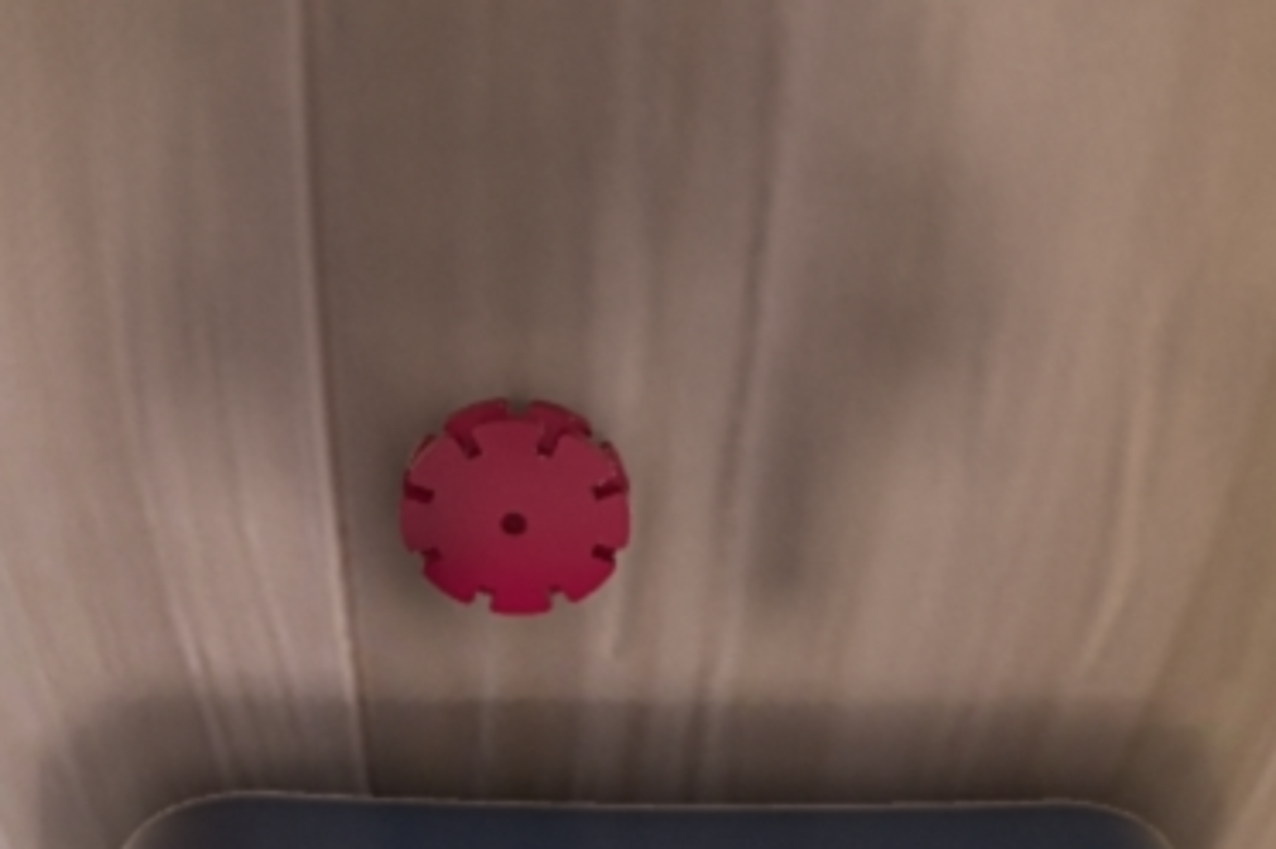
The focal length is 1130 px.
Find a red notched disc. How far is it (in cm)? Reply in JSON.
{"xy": [552, 494], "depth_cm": 15.4}
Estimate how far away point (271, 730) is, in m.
0.186
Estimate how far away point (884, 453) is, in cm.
15.8
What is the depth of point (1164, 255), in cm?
14.1
